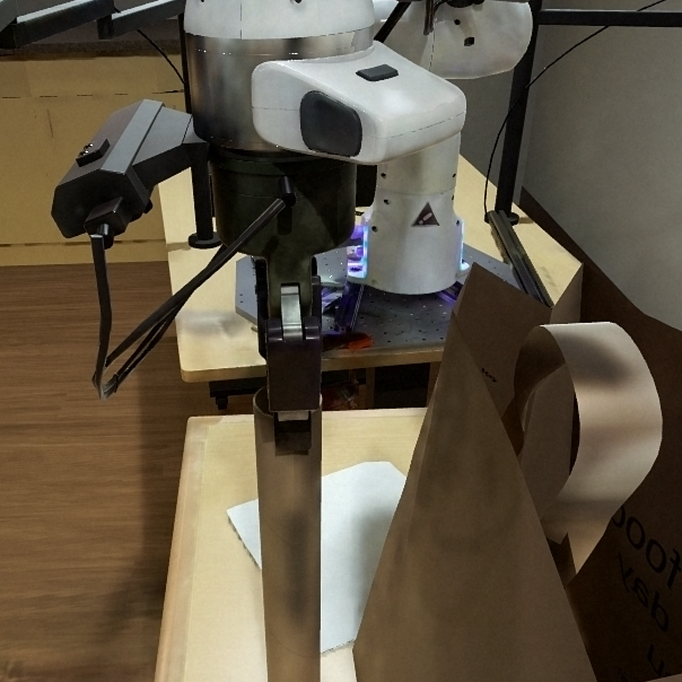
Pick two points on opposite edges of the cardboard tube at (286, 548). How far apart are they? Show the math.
Real size ≈ 4.1 cm
Opposite edges: (261, 548), (320, 548)
Apparent size = 320 - 261 = 59 px
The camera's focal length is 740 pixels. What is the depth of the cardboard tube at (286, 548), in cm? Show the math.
Depth = focal length · real size / apparent size = 740 · 4.1 / 59 = 51.4 cm
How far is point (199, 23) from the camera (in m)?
0.319
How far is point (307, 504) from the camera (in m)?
0.477
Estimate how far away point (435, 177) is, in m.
0.987
